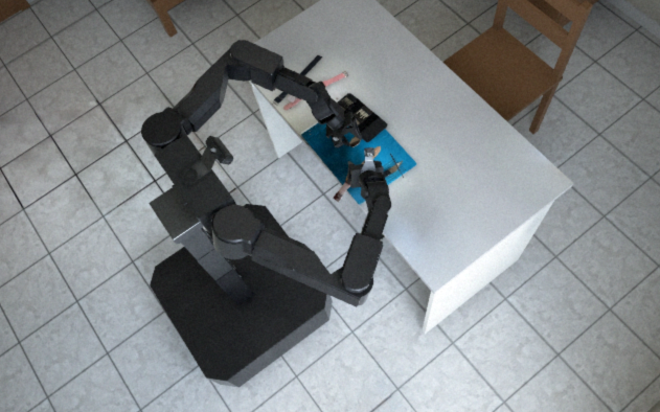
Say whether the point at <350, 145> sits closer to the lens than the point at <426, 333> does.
Yes.
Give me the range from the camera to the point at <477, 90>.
2.54 meters.
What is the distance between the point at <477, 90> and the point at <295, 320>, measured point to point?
1.25 meters.
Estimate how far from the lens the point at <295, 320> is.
2.41 meters.
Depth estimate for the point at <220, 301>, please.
2.47 meters.
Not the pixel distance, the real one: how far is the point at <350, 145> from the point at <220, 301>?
0.93 meters.
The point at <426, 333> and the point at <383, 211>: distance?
1.08 meters.
